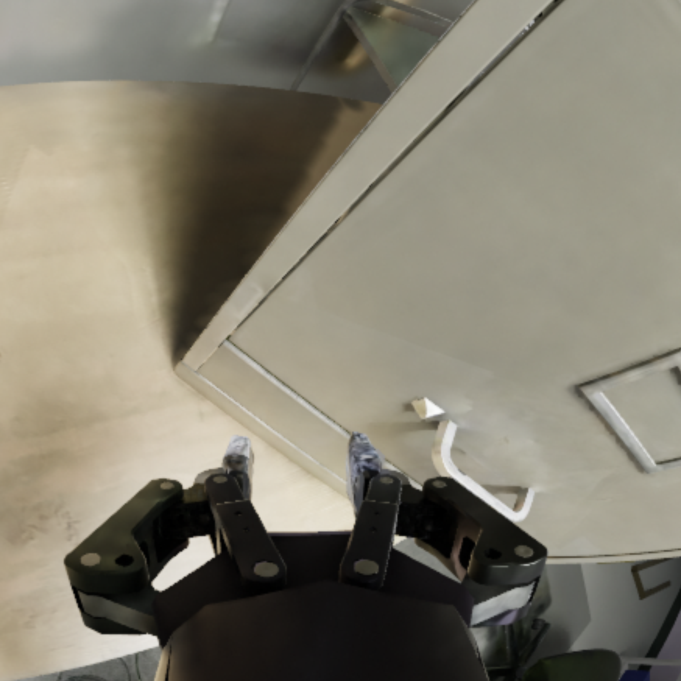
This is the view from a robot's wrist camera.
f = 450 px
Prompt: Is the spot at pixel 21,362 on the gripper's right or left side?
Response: Left, no doubt.

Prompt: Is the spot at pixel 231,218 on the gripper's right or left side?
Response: Left, no doubt.

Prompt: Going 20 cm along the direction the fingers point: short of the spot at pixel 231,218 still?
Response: yep

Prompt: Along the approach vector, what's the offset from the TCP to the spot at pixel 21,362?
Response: 15.7 cm in the pointing direction.

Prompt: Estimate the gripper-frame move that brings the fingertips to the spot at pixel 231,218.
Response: Move 6.6 cm to the left, 12.9 cm up and 32.8 cm forward.

